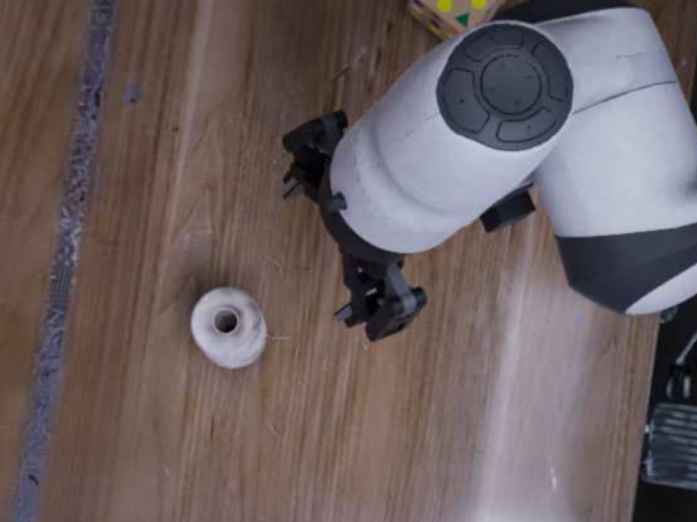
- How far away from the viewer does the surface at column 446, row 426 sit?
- around 1.47 m
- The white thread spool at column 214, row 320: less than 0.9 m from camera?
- no
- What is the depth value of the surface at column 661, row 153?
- around 1.02 m
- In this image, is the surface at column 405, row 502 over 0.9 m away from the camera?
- yes
